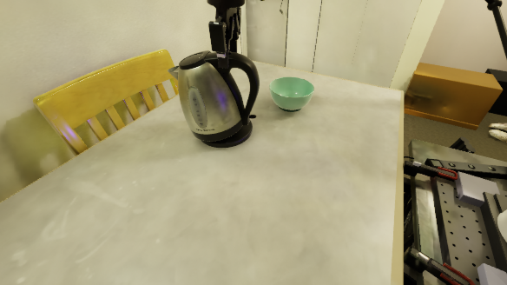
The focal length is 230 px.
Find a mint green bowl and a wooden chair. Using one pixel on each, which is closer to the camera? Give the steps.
Mint green bowl: at (291, 100), depth ≈ 71.5 cm
Wooden chair: at (82, 93), depth ≈ 63.6 cm
Compare the depths: 63.6 < 71.5
Closer: wooden chair
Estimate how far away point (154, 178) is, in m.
0.540
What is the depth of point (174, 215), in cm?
46.6
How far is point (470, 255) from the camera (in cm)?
40.9
